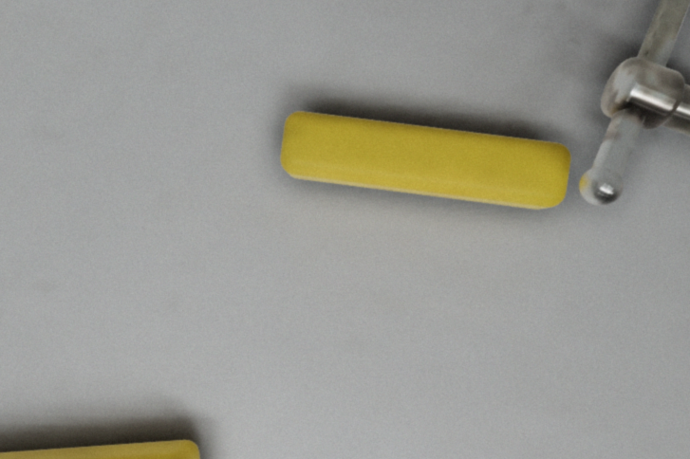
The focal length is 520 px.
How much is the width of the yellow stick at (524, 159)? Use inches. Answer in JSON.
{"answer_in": 0.5}
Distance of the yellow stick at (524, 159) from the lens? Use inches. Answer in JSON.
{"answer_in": 3.7}
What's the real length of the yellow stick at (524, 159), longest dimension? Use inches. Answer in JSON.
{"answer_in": 2.0}
